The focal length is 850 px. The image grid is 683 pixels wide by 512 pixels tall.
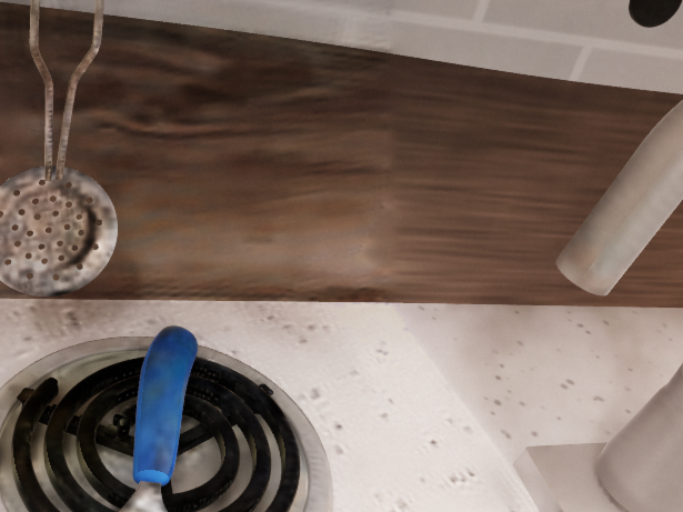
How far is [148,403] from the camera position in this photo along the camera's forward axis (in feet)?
0.964

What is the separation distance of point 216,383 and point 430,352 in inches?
4.95

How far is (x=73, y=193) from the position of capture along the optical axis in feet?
0.948

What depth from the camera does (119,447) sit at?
306mm

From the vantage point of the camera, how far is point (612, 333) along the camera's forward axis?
1.558 feet

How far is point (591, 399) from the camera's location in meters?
0.422

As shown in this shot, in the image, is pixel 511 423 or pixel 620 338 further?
pixel 620 338

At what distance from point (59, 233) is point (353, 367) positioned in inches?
6.18

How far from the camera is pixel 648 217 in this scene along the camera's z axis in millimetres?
253

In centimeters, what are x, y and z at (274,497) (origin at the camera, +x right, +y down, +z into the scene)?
(-2.4, 8.5, 29.8)

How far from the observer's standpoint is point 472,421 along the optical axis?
0.385 meters

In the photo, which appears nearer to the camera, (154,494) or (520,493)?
(154,494)

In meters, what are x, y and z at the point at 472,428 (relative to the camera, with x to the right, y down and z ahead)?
(0.058, 0.076, 0.381)

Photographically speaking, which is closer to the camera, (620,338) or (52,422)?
(52,422)

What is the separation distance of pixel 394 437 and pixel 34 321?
6.40 inches

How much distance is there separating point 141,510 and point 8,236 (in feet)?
0.336

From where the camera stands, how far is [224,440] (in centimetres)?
31.0
